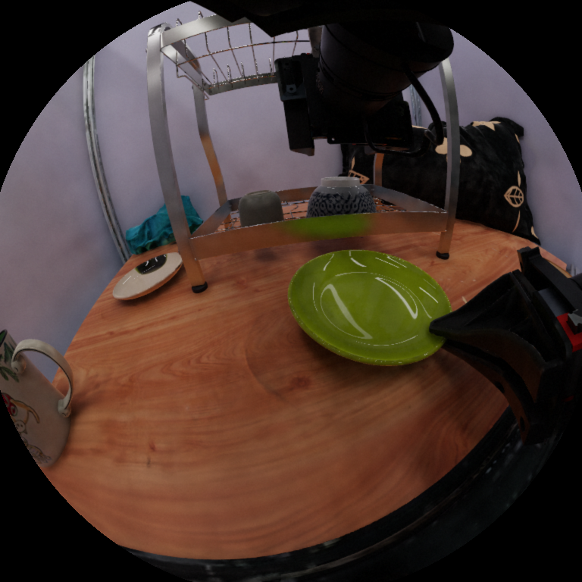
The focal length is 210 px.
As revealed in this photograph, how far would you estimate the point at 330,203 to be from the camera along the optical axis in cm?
25.9

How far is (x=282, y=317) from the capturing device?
21.6 centimetres

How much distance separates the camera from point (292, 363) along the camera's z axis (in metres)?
0.167

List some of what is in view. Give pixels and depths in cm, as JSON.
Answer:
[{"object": "green plate", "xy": [342, 306], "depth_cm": 18.2}, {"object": "container", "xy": [62, 364], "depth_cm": 9.9}, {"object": "silver metal dish rack", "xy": [439, 222], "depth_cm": 23.9}, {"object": "white plate", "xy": [167, 267], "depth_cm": 35.3}]

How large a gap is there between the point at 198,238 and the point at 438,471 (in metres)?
0.310

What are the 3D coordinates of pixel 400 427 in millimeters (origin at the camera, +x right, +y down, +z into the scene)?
(73, 91, 107)

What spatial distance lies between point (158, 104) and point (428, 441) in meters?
0.394

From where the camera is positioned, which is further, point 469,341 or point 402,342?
point 402,342

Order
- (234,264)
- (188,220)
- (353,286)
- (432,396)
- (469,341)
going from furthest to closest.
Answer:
(188,220), (234,264), (353,286), (432,396), (469,341)

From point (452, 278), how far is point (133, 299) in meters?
0.489

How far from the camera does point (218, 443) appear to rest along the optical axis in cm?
11.3

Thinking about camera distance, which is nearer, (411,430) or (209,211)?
(411,430)

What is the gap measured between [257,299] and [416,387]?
0.620ft

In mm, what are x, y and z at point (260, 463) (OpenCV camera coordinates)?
(-19, 108, 101)

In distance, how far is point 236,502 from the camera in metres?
0.078

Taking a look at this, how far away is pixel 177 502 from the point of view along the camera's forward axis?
2.84 inches

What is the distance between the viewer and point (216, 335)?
0.668 ft

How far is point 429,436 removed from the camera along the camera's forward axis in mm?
95
